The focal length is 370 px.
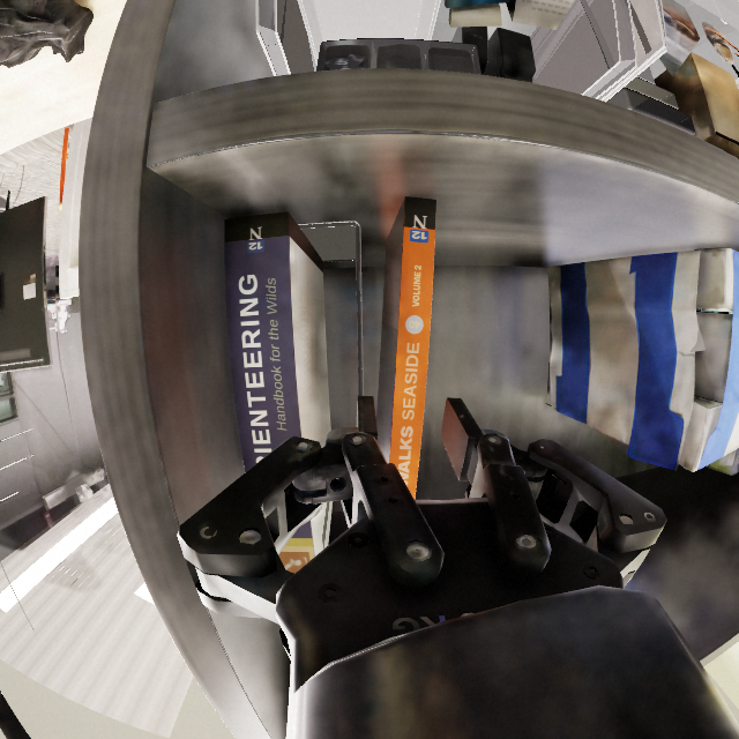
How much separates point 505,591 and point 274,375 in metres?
0.138

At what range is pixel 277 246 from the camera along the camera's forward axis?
16.1 cm

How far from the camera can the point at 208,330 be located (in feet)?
0.482

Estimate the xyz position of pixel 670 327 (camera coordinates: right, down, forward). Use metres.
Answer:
(0.252, -0.035, 0.233)

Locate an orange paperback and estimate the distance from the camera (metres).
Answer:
(410, 366), 0.166 metres

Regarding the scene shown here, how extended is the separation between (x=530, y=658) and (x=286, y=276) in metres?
0.165

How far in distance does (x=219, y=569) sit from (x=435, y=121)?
5.16 inches

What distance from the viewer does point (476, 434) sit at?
0.442 feet

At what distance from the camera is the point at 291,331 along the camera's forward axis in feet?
0.552

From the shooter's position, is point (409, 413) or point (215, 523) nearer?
point (215, 523)

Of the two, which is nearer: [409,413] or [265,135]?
[265,135]

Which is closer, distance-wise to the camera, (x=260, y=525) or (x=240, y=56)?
(x=260, y=525)

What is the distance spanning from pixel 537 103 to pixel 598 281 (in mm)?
296

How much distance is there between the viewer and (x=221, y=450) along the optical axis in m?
0.154

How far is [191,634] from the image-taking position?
0.116 m

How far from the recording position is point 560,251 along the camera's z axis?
30.2 cm

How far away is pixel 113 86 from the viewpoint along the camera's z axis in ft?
0.259

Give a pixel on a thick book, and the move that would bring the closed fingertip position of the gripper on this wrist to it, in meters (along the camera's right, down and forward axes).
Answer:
[283,280], offset (-0.058, -0.065, -0.007)

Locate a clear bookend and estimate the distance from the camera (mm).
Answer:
[327,243], 257 mm

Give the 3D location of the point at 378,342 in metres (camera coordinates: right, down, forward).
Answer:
(0.011, -0.034, 0.463)
